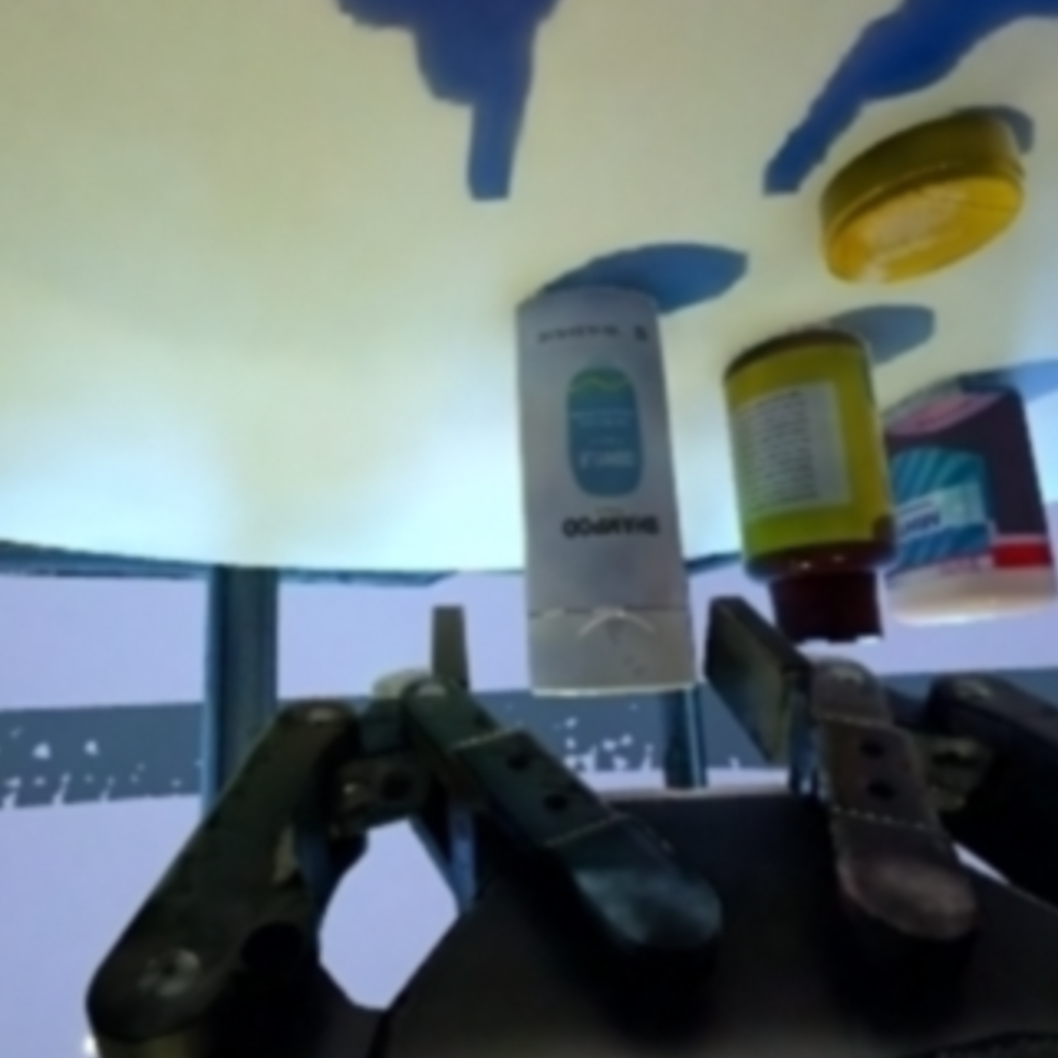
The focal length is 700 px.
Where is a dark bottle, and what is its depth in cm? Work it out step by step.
Position in the image: (776, 433)
Opposite edges: (796, 329), (831, 642)
Span in the image = sqrt((831 - 796)**2 + (642 - 329)**2) = 315 px
True span ~ 10.5 cm
Distance = focal length * true span / span in the image = 700 * 10.5 / 315 = 23.3 cm
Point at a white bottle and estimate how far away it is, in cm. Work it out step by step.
Position in the image: (627, 535)
Opposite edges: (589, 287), (606, 609)
Span in the image = sqrt((606 - 589)**2 + (609 - 287)**2) = 322 px
True span ~ 9.6 cm
Distance = focal length * true span / span in the image = 700 * 9.6 / 322 = 20.9 cm
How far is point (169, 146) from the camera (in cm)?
14.9
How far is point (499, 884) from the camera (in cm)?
8.2
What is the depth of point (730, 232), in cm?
18.5
